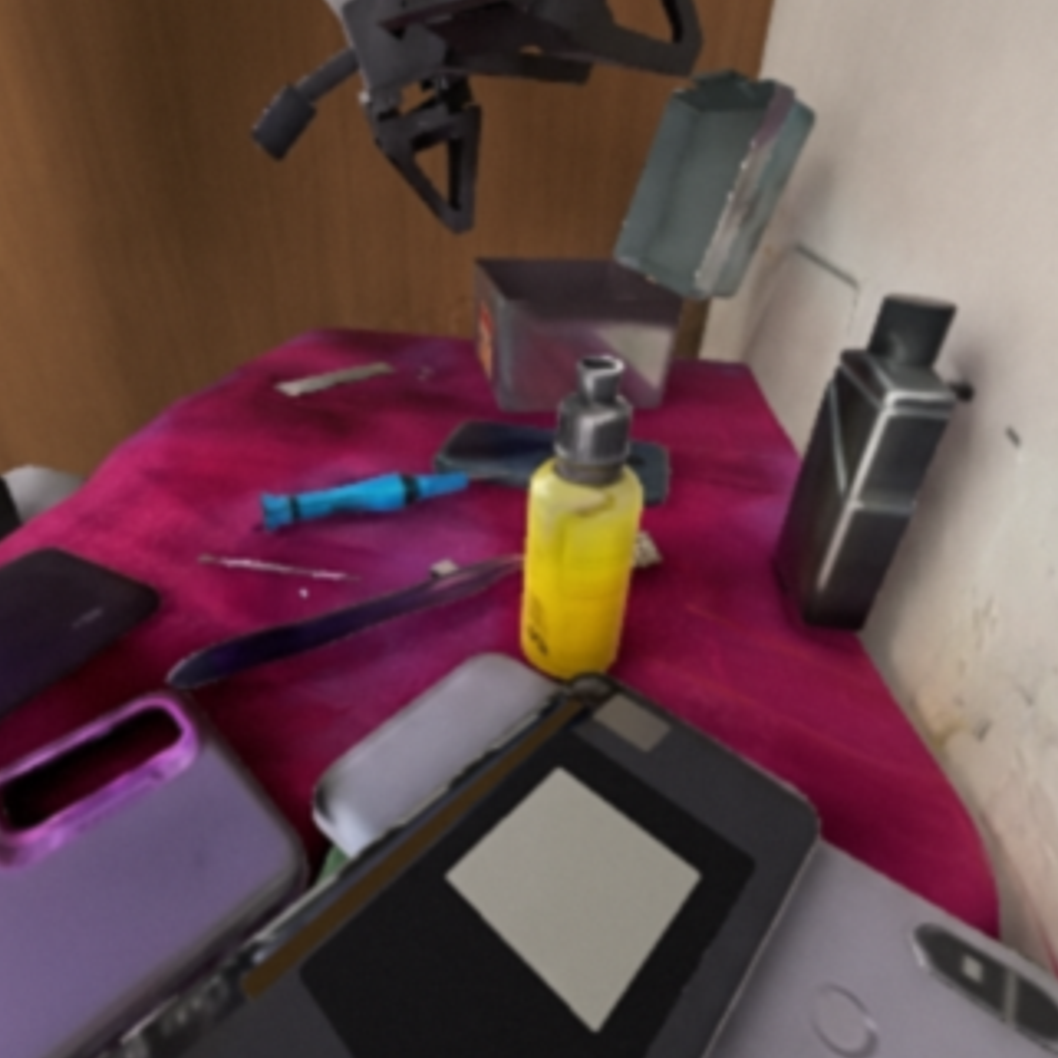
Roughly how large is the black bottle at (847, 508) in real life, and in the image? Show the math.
Physical size ~ 9.7 cm
Edges: (804, 622), (902, 365)
Apparent size = sqrt((902 - 804)**2 + (622 - 365)**2) = 275 px
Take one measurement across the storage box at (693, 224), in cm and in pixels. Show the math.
Physical size ~ 23.8 cm
Edges: (494, 393), (813, 124)
Apparent size = sqrt((813 - 494)**2 + (393 - 124)**2) = 417 px
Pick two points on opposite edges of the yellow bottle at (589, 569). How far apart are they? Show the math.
Physical size ~ 3.3 cm
Edges: (524, 563), (629, 574)
Apparent size = sqrt((629 - 524)**2 + (574 - 563)**2) = 106 px
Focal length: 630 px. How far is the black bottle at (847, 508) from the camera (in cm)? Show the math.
Distance = focal length * physical size / apparent size = 630 * 9.7 / 275 = 22.2 cm
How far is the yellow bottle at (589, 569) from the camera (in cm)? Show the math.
Distance = focal length * physical size / apparent size = 630 * 3.3 / 106 = 19.6 cm
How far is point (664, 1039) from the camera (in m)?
0.108
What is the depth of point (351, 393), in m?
0.439
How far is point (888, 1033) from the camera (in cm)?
11.7
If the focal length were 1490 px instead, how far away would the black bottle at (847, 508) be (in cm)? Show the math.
Distance = focal length * physical size / apparent size = 1490 * 9.7 / 275 = 52.6 cm
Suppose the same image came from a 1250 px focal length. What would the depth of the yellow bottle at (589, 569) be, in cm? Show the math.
Distance = focal length * physical size / apparent size = 1250 * 3.3 / 106 = 38.9 cm
